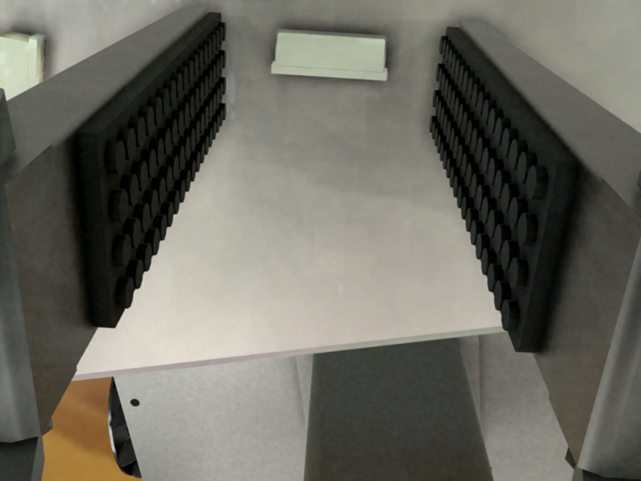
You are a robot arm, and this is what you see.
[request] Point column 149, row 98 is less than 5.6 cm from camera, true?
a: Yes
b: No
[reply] b
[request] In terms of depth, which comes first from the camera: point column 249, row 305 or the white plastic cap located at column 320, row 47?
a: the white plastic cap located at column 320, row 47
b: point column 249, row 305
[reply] a
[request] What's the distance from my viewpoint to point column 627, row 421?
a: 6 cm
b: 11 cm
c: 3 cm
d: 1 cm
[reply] a
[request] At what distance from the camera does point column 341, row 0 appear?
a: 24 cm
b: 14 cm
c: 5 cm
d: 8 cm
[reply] b
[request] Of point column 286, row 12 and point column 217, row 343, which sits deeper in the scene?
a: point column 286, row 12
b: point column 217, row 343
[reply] b
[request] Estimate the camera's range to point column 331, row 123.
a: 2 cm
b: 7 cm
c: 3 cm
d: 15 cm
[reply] d
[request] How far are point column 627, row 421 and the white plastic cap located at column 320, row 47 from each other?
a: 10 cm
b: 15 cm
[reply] a
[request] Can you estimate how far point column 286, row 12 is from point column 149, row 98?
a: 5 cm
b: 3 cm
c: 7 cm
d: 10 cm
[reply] c
